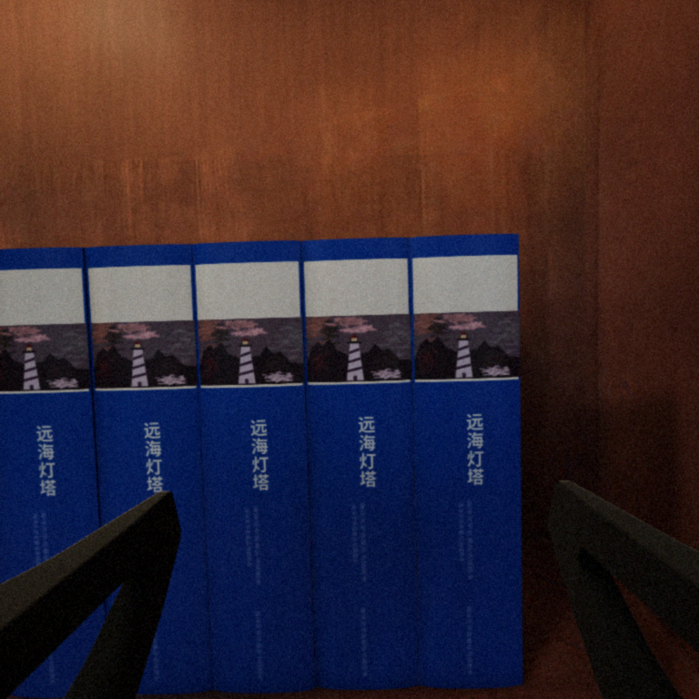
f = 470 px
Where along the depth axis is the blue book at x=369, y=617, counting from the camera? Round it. 22 cm.
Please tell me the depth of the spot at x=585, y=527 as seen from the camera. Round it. 9 cm.
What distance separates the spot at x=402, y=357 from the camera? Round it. 22 cm.
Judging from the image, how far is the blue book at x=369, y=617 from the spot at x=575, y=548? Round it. 16 cm.
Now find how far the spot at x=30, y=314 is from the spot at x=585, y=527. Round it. 23 cm.
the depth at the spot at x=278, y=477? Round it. 22 cm.
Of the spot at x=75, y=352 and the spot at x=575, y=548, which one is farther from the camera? The spot at x=75, y=352.
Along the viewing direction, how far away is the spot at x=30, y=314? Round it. 22 cm.
